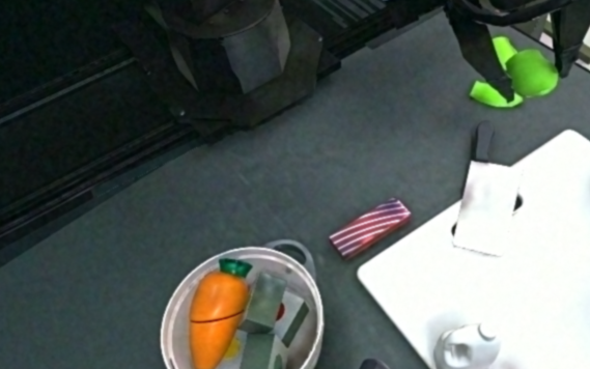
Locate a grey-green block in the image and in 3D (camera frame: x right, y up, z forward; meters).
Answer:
[271,359], at (-0.017, -0.125, 0.322)

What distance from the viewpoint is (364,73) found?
0.558 meters

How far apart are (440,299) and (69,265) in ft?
1.129

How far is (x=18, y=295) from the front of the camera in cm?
43.6

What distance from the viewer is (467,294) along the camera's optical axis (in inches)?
14.30

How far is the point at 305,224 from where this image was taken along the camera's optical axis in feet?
1.433

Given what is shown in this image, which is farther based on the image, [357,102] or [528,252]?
[357,102]

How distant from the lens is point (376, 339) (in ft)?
1.179

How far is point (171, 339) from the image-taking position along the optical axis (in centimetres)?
33.5

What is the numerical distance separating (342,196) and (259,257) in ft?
0.404

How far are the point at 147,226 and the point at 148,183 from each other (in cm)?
5.5

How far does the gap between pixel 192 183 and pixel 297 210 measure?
0.120 m

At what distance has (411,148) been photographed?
1.557 ft

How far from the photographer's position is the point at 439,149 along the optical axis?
18.44 inches

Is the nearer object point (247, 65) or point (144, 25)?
point (247, 65)

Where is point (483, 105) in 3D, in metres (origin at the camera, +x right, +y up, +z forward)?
(0.212, 0.089, 0.498)

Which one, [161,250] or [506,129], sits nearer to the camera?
[161,250]

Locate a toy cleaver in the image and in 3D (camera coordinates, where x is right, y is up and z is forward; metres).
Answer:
[481, 225], at (0.169, -0.037, 0.397)

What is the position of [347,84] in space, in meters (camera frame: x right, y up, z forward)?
(0.065, 0.120, 0.549)

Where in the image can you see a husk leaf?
(523, 63)
